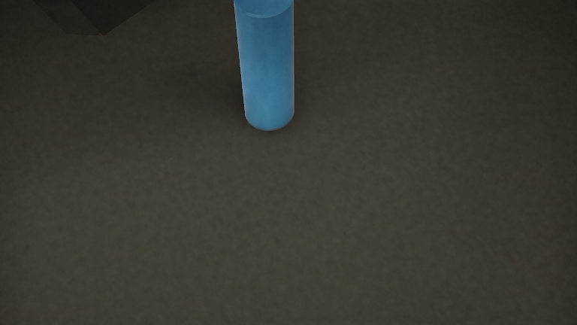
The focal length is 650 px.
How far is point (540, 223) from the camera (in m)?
0.192
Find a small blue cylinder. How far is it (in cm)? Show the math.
Location: (262, 64)
Edge pixels: (240, 65), (293, 65)
Size in pixels = 293 - 240 = 53 px
True size ≈ 1.6 cm
Depth = focal length * true size / size in pixels = 650 * 1.6 / 53 = 19.6 cm
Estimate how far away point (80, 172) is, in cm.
20.2
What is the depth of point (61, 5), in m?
0.106
